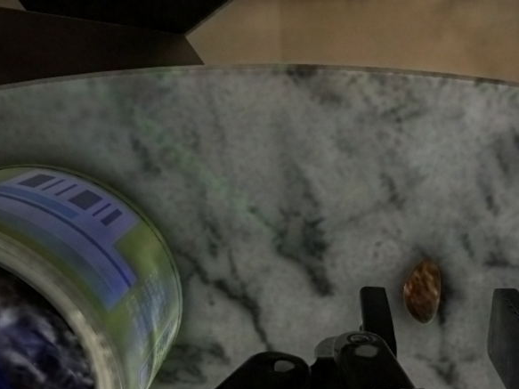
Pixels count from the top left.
The physical width of the almond at (417,286) comes out to one centimetre.
At its longest, the almond at (417,286) measures roughly two centimetres.
The estimated depth of the almond at (417,286) from the camera is eighteen centimetres.
